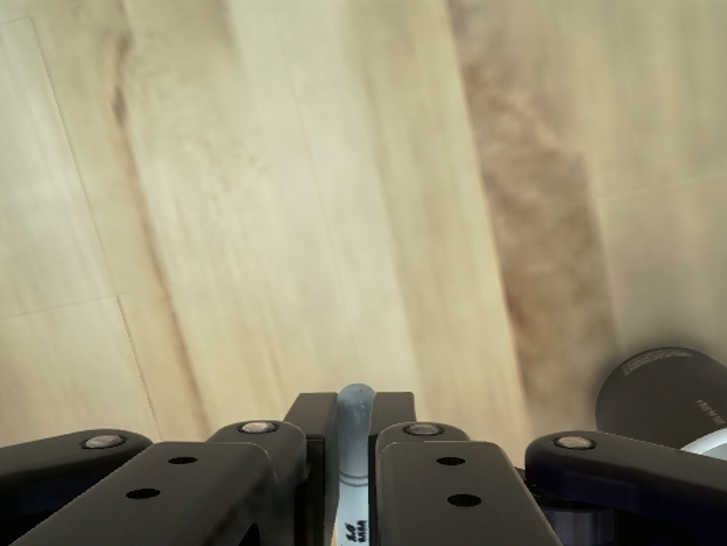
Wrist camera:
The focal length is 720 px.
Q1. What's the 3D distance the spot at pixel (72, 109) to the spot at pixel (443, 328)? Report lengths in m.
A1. 0.182 meters

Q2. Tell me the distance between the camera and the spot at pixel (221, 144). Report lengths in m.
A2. 0.302 meters

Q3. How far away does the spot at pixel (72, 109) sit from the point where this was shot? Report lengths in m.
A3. 0.307 meters

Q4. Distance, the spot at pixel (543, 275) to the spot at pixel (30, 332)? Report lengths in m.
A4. 0.230 meters

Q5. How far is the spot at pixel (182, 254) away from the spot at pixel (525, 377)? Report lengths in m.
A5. 0.158 meters

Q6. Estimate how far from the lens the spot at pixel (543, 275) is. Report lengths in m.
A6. 0.296 meters

